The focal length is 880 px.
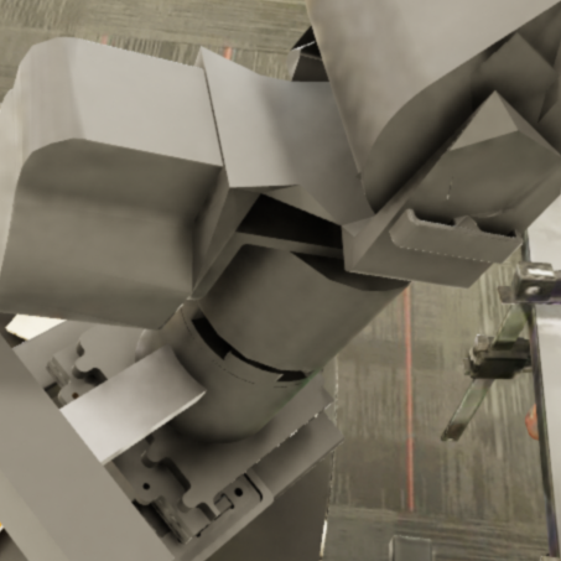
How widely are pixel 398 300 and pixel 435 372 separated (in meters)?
0.18

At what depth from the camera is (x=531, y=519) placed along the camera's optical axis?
156.7 cm

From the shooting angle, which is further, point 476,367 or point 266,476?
point 476,367

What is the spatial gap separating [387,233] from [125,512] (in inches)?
4.43

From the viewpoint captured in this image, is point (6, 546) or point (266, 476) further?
point (6, 546)

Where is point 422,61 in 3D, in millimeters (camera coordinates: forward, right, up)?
(181, 29, 44)

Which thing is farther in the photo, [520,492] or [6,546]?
[520,492]

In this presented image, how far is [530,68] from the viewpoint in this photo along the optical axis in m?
0.18

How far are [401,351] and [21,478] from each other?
1565 millimetres

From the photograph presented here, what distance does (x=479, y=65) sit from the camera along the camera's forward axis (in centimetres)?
18.1

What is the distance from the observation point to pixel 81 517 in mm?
240

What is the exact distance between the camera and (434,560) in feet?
4.93

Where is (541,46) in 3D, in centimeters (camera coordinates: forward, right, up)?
(18.5, 5.3, 4.8)

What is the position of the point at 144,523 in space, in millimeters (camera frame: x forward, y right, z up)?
(248, -39, -70)

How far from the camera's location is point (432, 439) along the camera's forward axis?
1651 millimetres

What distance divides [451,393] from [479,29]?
1.59 m

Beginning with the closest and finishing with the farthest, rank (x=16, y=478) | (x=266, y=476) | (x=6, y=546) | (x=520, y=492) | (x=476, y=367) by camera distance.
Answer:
(x=16, y=478), (x=266, y=476), (x=6, y=546), (x=476, y=367), (x=520, y=492)

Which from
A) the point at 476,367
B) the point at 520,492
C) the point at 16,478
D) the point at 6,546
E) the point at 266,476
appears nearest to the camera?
the point at 16,478

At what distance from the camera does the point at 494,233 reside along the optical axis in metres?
0.21

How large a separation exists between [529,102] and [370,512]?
4.710ft

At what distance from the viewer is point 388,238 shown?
203 mm

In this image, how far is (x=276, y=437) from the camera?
32.3cm

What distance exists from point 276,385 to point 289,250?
6.2 centimetres
